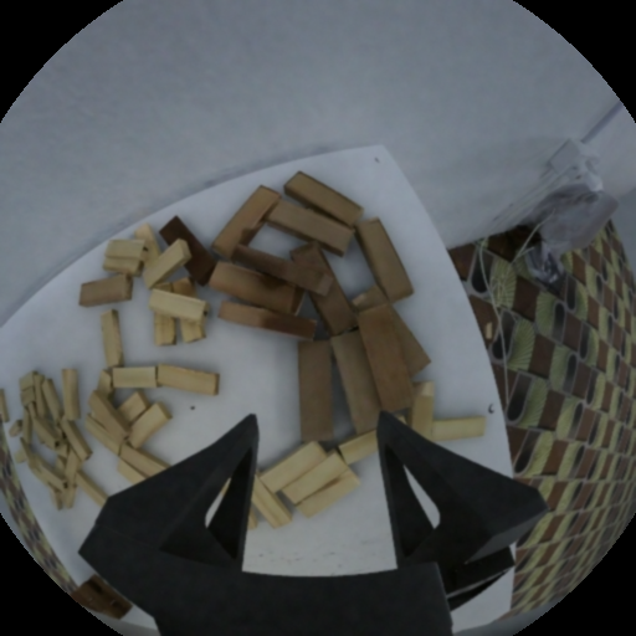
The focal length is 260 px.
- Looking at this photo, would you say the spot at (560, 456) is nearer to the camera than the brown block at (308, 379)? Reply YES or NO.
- NO
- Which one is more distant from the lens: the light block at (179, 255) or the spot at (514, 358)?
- The spot at (514, 358), it's more distant.
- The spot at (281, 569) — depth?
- 14.9cm.
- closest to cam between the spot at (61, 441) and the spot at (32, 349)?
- The spot at (61, 441), I think.
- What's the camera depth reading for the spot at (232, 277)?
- Roughly 18.1cm.
